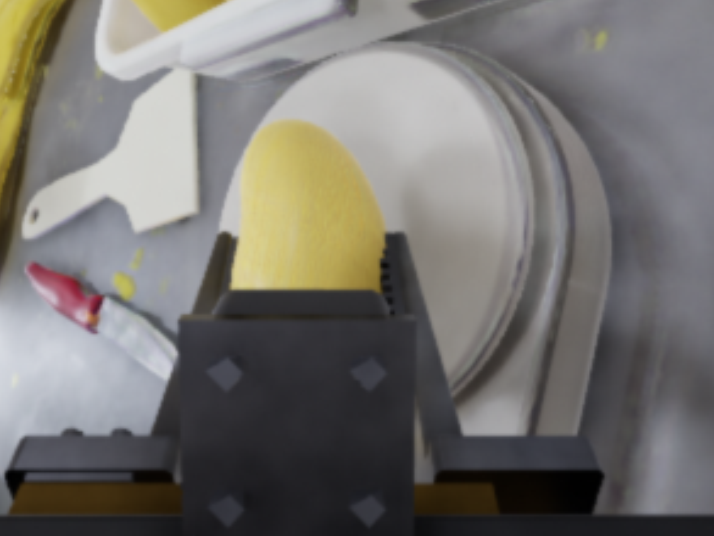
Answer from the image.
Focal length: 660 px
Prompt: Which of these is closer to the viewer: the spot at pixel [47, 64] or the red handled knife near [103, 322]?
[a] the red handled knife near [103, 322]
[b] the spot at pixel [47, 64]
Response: a

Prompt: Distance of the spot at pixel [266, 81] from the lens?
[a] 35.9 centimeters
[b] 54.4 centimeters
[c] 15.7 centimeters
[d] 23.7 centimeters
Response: a

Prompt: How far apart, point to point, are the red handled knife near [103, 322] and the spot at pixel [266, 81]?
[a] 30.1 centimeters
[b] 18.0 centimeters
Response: b

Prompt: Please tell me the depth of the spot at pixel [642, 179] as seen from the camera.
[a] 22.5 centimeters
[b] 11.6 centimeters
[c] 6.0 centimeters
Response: a

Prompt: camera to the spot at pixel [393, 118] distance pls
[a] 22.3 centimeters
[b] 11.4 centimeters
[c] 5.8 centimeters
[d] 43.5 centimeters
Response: a

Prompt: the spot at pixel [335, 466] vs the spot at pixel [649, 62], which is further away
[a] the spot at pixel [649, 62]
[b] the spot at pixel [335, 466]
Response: a

